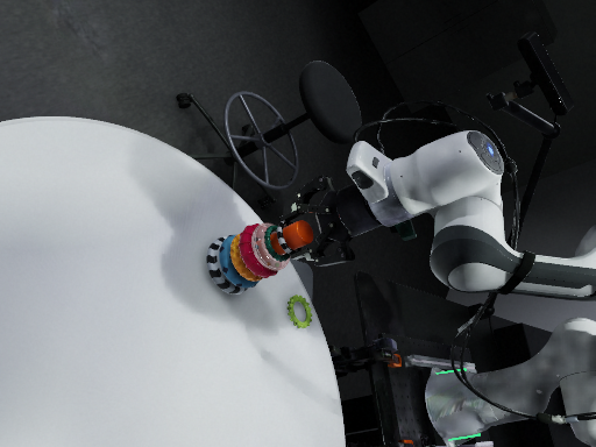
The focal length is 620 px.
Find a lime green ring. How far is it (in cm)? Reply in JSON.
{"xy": [304, 323], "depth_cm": 121.2}
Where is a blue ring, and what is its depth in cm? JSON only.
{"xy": [231, 275], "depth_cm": 104.6}
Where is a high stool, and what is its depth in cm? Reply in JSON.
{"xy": [319, 94], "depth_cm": 237.6}
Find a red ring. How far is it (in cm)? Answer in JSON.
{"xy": [260, 268], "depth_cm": 102.4}
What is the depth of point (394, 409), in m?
1.33
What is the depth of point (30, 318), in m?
0.79
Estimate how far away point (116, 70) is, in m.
2.60
